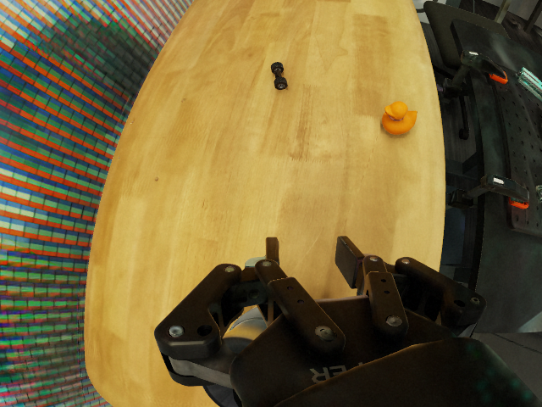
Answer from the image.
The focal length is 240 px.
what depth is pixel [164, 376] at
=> The estimated depth of pixel [164, 376] from the camera is 301 millimetres.
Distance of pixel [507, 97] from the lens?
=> Pixel [507, 97] appears at a camera distance of 235 millimetres.
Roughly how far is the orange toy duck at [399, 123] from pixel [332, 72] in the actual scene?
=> Measured point to point, the orange toy duck at [399, 123] and pixel [332, 72] are 144 millimetres apart.
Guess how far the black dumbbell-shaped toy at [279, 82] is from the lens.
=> The black dumbbell-shaped toy at [279, 82] appears at a camera distance of 337 millimetres.
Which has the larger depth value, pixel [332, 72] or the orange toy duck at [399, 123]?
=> Comparing pixel [332, 72] with the orange toy duck at [399, 123], the object at greater depth is pixel [332, 72].
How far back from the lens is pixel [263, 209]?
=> Pixel [263, 209] is at a depth of 320 millimetres.
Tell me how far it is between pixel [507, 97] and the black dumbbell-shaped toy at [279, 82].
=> Measured in 3D, the distance from pixel [507, 97] to the black dumbbell-shaped toy at [279, 82] is 401 millimetres.
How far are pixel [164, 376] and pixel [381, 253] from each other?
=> The Euclidean distance from pixel [164, 376] to pixel [381, 253] measures 388 millimetres.
